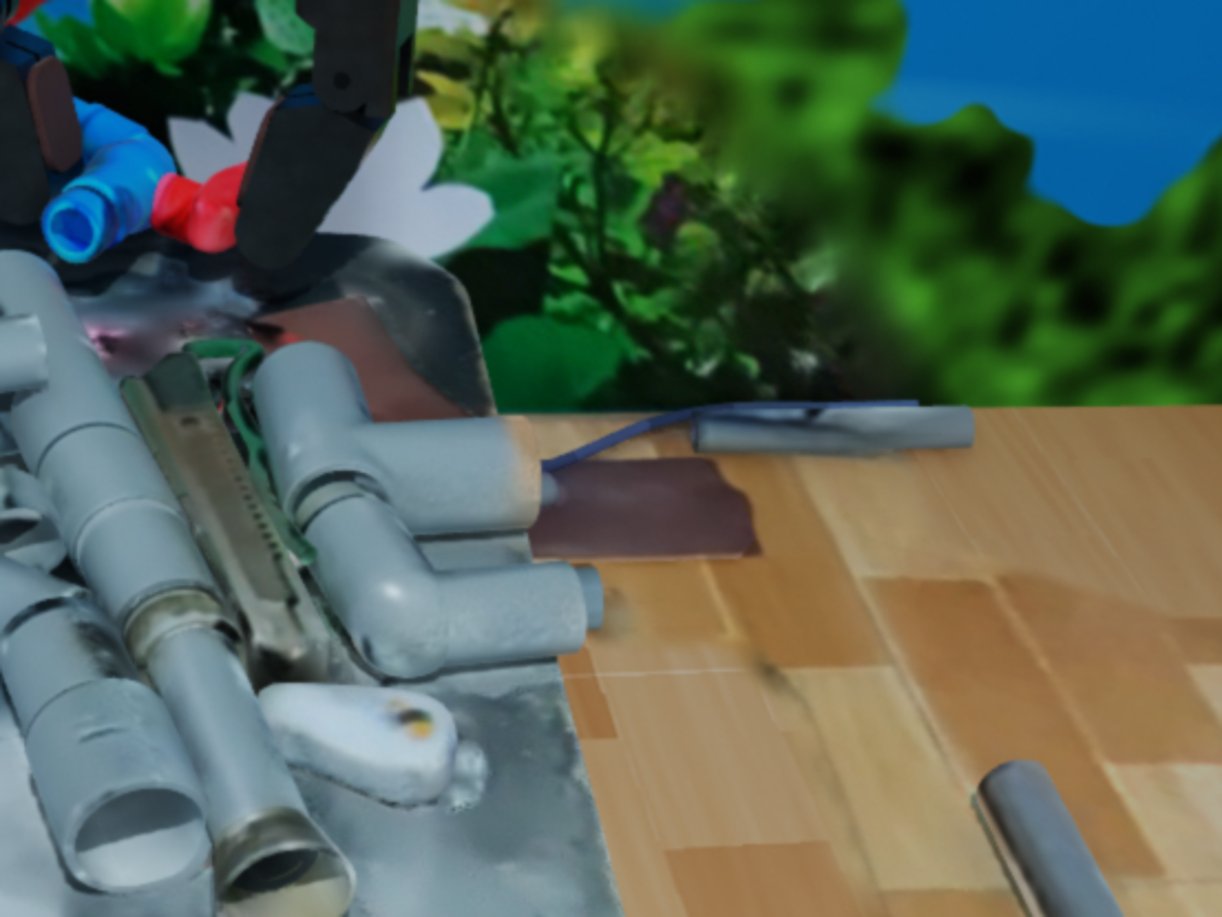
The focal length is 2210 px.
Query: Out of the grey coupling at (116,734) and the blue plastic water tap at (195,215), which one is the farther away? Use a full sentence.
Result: Between the grey coupling at (116,734) and the blue plastic water tap at (195,215), the more distant from the lens is the blue plastic water tap.
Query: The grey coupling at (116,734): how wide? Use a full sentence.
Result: Edge to edge, the grey coupling at (116,734) spans 3.2 cm.
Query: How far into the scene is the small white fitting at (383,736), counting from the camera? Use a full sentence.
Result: From the look of it, the small white fitting at (383,736) is 49.3 cm from the camera.
